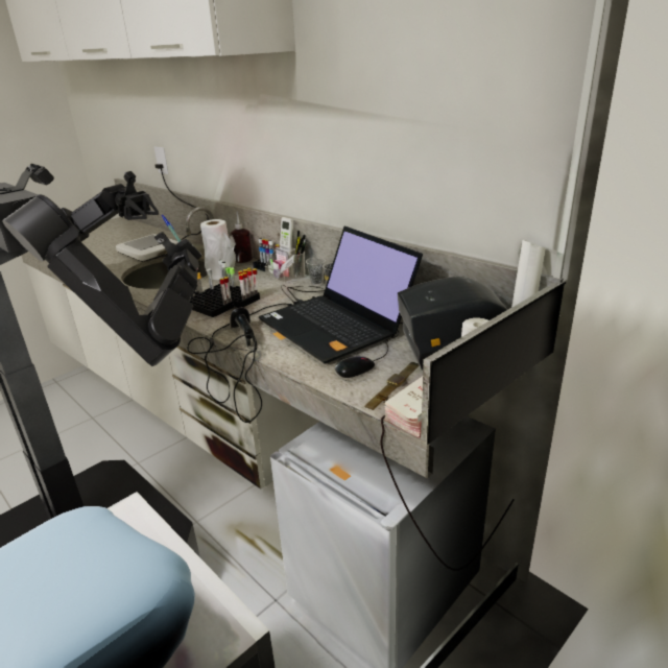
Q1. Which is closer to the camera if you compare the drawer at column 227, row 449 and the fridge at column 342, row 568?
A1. fridge

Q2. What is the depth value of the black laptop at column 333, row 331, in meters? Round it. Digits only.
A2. 1.6

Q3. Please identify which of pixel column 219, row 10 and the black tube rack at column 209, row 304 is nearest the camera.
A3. pixel column 219, row 10

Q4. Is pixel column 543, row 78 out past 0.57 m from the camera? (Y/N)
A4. Y

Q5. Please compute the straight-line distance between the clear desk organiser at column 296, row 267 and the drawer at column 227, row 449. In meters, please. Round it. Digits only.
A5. 0.7

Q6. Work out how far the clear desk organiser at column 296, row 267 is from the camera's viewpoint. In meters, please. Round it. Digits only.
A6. 2.0

